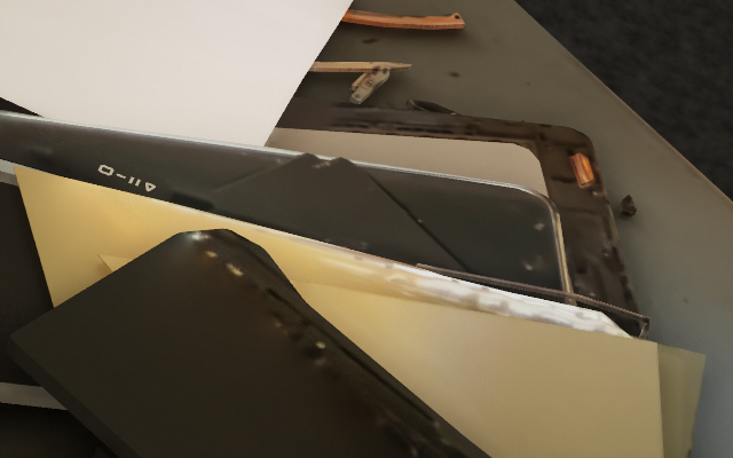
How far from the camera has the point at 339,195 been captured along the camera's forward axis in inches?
17.78

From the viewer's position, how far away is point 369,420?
40.3 cm

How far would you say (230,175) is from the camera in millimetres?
447

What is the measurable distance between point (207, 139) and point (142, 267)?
2.18 inches

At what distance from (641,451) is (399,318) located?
55mm

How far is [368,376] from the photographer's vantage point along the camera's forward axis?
1.346 ft

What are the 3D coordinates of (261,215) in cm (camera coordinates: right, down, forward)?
(-2.2, -0.3, 44.2)

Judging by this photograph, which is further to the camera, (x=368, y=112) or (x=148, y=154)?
(x=368, y=112)

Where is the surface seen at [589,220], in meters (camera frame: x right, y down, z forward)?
(0.050, -0.002, 0.481)

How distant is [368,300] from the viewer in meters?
0.429

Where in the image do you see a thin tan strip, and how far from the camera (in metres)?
(388, 66), 0.503 metres

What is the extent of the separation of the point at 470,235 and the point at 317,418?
7.1 cm

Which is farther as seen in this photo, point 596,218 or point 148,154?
point 596,218

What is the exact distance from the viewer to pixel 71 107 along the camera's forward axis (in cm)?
45.5

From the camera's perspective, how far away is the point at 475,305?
1.441 ft

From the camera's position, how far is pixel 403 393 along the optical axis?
41.0 centimetres

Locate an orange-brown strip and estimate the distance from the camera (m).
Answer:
[432,24], 0.517 m

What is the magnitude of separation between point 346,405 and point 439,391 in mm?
23

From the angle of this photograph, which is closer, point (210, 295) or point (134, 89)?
point (210, 295)
